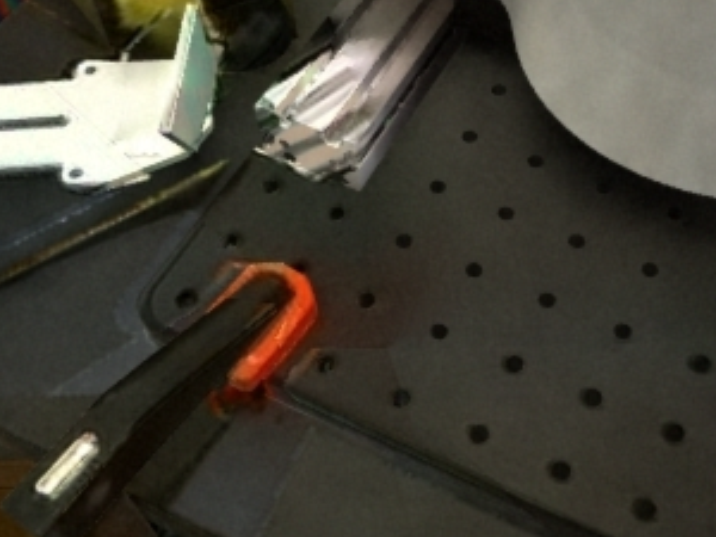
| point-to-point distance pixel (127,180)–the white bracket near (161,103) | 3.5 centimetres. |
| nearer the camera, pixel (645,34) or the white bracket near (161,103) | Pixel (645,34). |
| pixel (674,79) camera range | 25.4 centimetres. |
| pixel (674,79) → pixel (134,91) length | 20.4 centimetres. |
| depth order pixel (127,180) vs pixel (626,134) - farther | Pixel (127,180). |
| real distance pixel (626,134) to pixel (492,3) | 8.0 centimetres. |
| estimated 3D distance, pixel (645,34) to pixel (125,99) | 19.9 centimetres. |
